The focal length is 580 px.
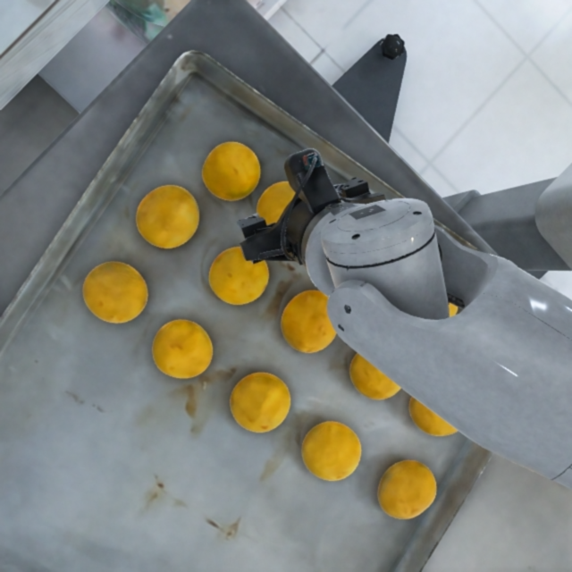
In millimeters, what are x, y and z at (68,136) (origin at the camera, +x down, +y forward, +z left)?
(-173, 673, 252)

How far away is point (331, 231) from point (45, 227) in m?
0.416

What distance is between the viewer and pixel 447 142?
1.699 m

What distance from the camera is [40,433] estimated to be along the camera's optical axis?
67.8cm

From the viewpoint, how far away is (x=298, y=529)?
0.732 m

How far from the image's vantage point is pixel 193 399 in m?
0.705

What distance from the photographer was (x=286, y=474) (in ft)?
2.384

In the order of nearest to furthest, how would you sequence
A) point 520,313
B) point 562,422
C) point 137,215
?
point 562,422 → point 520,313 → point 137,215

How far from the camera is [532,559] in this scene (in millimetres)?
788

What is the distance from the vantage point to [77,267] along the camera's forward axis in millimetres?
678

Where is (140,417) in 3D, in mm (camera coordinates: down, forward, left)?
(158, 696, 174)

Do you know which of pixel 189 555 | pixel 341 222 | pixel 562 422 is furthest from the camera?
pixel 189 555

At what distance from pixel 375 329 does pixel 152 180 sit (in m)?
0.413

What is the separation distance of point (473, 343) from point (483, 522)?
0.542m

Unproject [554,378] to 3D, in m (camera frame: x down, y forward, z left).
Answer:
(0.052, 0.326, -0.150)

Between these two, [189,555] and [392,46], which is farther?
[392,46]

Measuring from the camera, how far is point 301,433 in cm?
72.8

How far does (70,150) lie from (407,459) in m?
0.563

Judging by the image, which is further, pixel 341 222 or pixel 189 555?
pixel 189 555

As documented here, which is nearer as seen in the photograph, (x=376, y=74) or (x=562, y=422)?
(x=562, y=422)

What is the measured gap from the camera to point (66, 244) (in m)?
0.662

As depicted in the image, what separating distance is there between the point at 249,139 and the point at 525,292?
42.9 cm

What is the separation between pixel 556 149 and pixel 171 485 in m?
1.557
